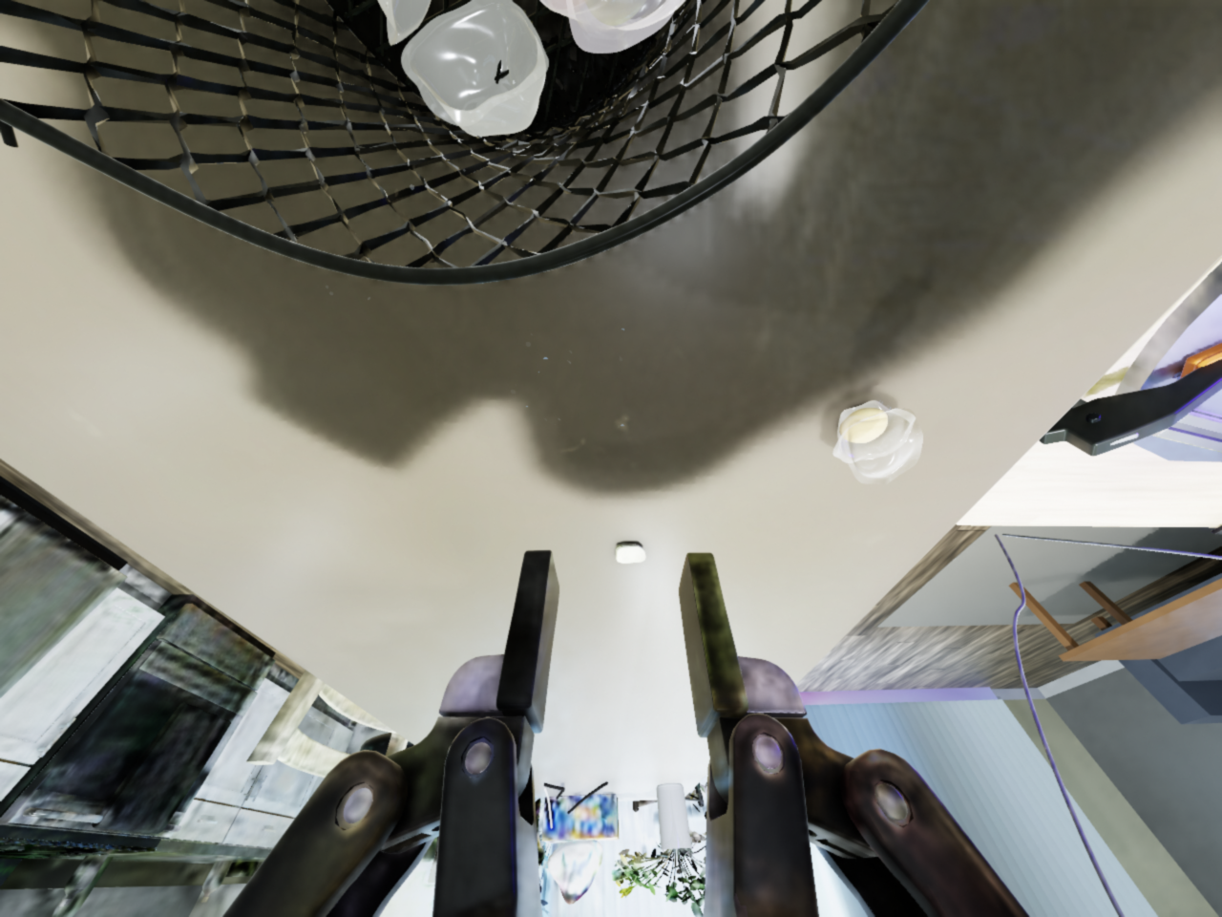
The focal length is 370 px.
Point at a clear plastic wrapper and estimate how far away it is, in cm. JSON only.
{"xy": [871, 439], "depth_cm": 18.8}
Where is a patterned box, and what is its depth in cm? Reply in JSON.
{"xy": [591, 810], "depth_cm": 114.3}
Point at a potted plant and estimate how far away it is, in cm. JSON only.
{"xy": [701, 885], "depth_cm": 95.2}
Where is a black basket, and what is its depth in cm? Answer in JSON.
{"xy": [205, 210], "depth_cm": 6.0}
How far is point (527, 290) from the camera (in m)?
0.166
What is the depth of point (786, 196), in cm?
14.5
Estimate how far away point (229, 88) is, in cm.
7.5
